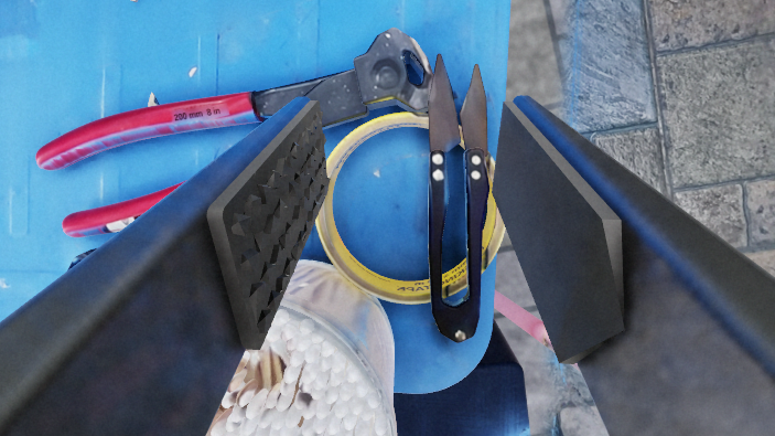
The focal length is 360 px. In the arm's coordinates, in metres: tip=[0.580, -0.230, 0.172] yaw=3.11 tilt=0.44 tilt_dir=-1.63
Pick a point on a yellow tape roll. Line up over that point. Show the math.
Yellow tape roll: at (325, 219)
Spot straight below the gripper: (407, 156)
Gap right in the image ≈ -0.038 m
Gap up in the image ≈ -0.030 m
Image right, in the arm's axes = (cos(yaw), sin(yaw)) = (cos(3.11), sin(3.11)) = (-1.000, 0.032)
Image up, in the arm's axes = (-sin(yaw), cos(yaw)) = (-0.032, -1.000)
Move = gap right × image right + gap up × image up = -0.038 × (-1.000, 0.032) + (-0.030) × (-0.032, -1.000) = (0.039, 0.029) m
Target = tip + move = (0.580, -0.230) + (0.039, 0.029) = (0.619, -0.201) m
Length of the move = √(0.039² + 0.029²) = 0.049 m
Lined up to begin with (within 0.02 m)? 0.049 ≥ 0.02, so no
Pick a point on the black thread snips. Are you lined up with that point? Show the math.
Black thread snips: at (453, 317)
Spot straight below the gripper: (407, 156)
Gap right in the image ≈ 0.020 m
Gap up in the image ≈ -0.070 m
Image right, in the arm's axes = (cos(yaw), sin(yaw)) = (cos(3.11), sin(3.11)) = (-1.000, 0.032)
Image up, in the arm's axes = (-sin(yaw), cos(yaw)) = (-0.032, -1.000)
Move = gap right × image right + gap up × image up = 0.020 × (-1.000, 0.032) + (-0.070) × (-0.032, -1.000) = (-0.018, 0.071) m
Target = tip + move = (0.580, -0.230) + (-0.018, 0.071) = (0.562, -0.159) m
Length of the move = √((-0.018)² + 0.071²) = 0.073 m
Lined up (within 0.02 m)? 0.073 ≥ 0.02, so no
